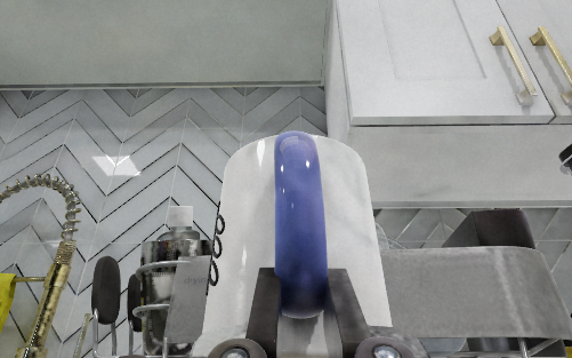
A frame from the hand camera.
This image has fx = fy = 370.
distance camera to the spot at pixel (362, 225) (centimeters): 16.2
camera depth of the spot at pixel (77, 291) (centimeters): 74.8
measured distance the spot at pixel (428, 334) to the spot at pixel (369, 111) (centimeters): 34.6
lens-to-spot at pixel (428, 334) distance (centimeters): 26.0
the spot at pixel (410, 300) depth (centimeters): 27.2
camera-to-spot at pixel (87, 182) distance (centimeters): 86.5
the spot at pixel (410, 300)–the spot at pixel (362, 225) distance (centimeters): 14.1
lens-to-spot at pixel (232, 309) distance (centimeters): 14.1
